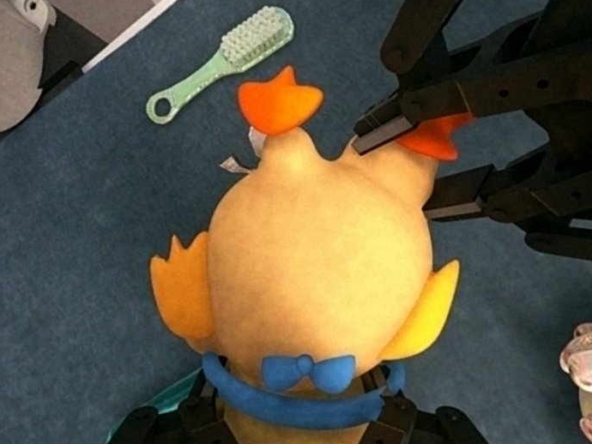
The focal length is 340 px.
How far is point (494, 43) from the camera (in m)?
0.11
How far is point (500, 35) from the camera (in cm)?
10.7
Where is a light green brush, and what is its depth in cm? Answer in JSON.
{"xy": [247, 43], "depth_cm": 30.0}
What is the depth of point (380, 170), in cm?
15.6
